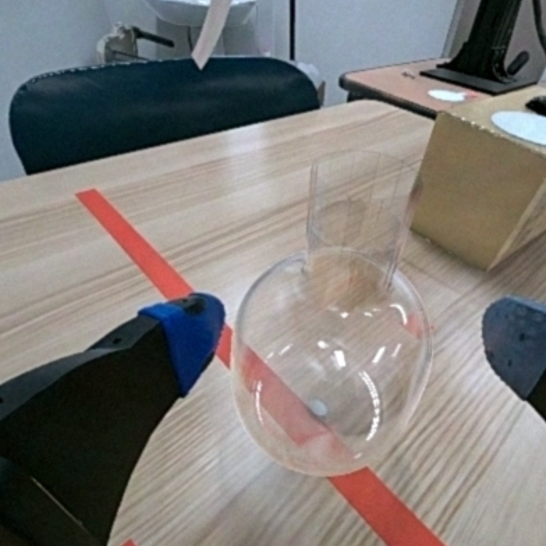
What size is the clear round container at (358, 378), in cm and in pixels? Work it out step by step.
Actual size ≈ 12.7 cm
Edge pixels: (332, 152), (332, 476)
Apparent size = 476 − 152 = 324 px
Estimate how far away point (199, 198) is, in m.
0.347
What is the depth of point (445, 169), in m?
0.280
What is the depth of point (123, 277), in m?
0.260
